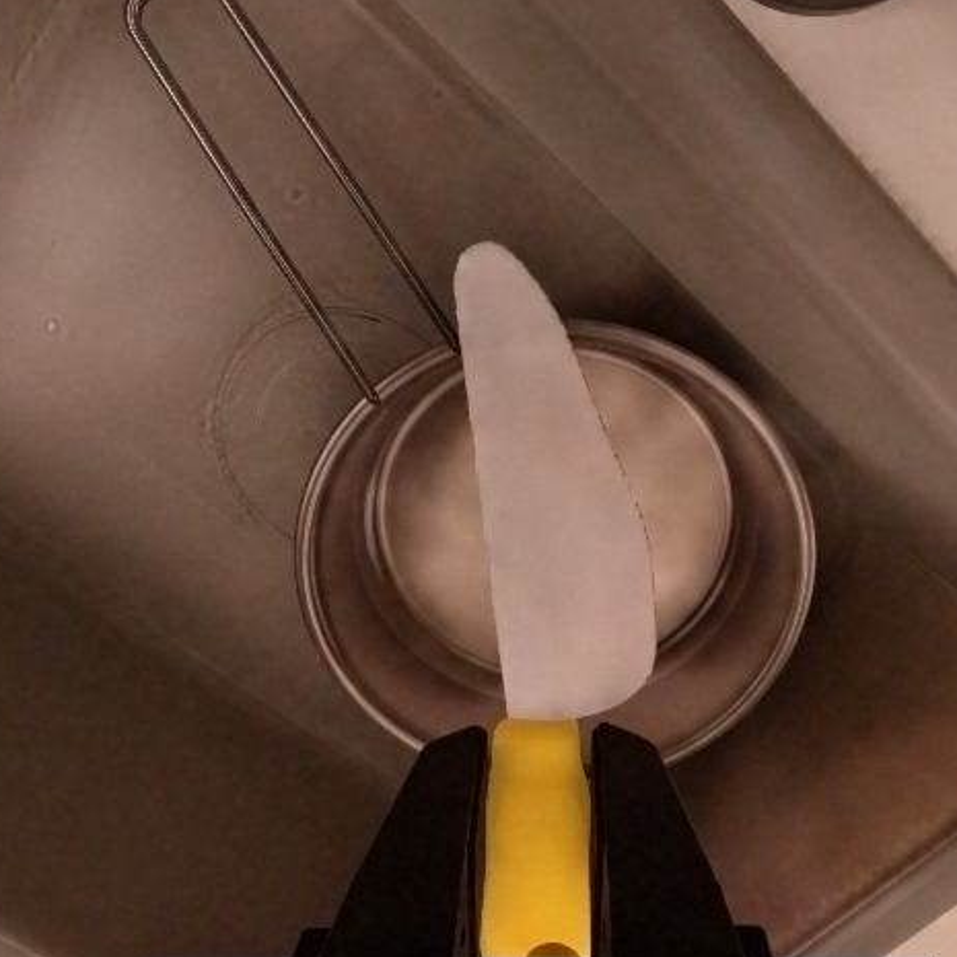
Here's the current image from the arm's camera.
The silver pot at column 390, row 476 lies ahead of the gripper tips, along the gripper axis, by 4.4 centimetres.
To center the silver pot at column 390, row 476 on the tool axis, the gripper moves 3.5 centimetres left and 4.1 centimetres up.
